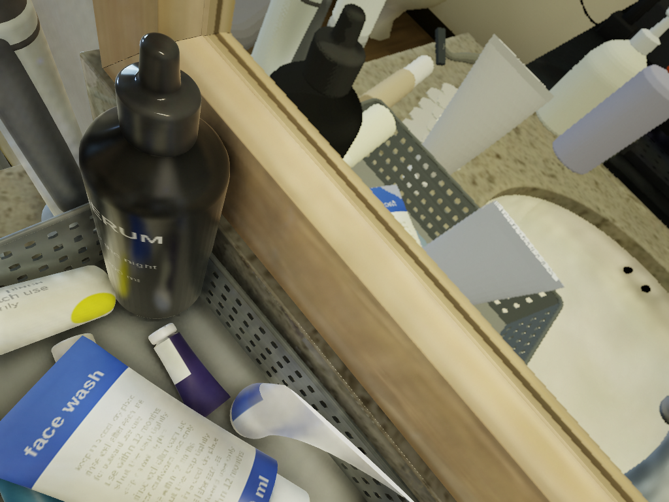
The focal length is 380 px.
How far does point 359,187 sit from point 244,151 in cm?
4.9

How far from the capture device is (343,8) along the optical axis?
11.1 centimetres

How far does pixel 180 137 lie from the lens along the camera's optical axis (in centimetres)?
12.4

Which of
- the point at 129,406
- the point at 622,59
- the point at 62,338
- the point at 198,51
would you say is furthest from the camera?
the point at 62,338

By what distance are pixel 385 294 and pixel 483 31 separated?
0.277 feet

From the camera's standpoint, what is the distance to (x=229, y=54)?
156 millimetres

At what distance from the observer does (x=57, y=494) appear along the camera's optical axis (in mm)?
157

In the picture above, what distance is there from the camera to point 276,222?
0.16 meters

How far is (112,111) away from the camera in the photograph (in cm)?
13.7

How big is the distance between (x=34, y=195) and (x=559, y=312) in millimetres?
295

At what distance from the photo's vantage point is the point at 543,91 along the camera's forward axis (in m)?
0.09

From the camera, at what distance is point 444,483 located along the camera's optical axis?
17.1 cm

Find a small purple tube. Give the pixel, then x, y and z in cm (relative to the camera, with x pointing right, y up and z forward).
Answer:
[187, 377], at (-8.3, -7.2, 21.5)

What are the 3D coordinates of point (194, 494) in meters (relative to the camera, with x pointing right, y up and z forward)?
(-0.060, -0.105, 0.163)

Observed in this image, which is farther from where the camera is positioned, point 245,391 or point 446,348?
point 245,391

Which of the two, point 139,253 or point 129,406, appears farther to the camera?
point 129,406

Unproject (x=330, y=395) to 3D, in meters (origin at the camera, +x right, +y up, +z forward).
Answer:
(-0.002, -0.072, 0.191)
